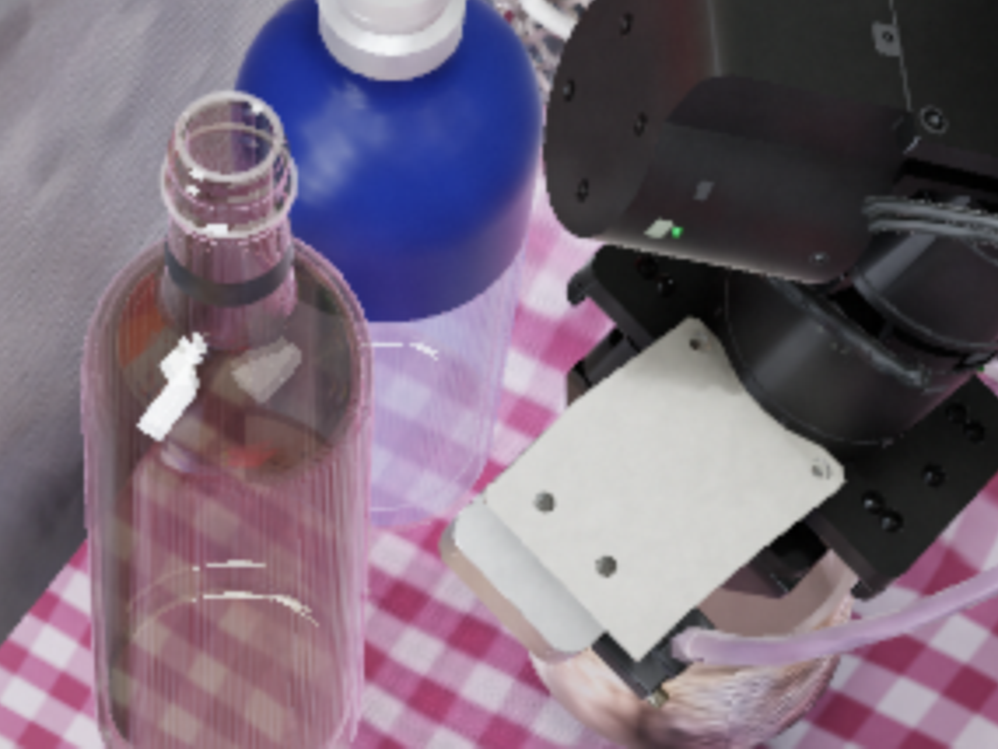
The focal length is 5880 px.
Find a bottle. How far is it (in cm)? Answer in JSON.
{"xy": [211, 386], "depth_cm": 144.6}
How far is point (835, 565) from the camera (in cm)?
164.0
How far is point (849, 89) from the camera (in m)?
1.240
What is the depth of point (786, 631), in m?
1.644
